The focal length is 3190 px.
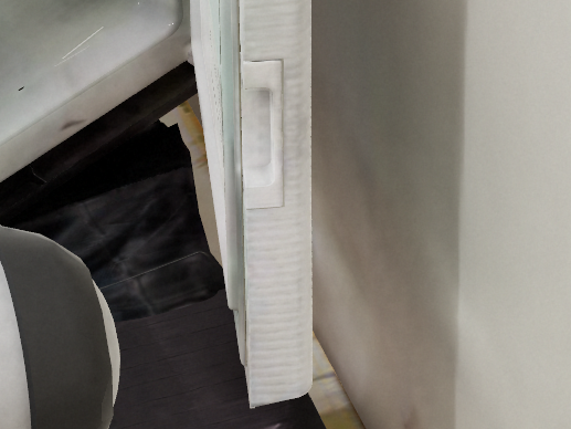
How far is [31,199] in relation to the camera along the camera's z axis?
2.08 meters

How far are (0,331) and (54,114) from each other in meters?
0.81

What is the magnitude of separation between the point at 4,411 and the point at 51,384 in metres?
0.02

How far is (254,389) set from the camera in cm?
191.5

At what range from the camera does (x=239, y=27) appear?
174.5cm

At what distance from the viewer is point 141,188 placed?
2.13 m

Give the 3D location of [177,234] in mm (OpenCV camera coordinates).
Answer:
(-71, 13, 2103)

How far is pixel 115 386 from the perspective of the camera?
132.3 centimetres

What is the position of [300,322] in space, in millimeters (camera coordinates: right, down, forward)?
(9, 63, 1881)

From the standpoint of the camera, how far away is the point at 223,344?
2.03 meters

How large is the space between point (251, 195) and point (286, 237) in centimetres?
4.1

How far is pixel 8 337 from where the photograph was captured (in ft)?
4.22

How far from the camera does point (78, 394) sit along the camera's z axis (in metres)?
1.30

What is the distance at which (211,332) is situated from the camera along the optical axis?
203.8 centimetres

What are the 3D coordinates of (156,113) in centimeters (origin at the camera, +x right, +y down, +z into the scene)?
(-8.7, -6.8, 214.5)
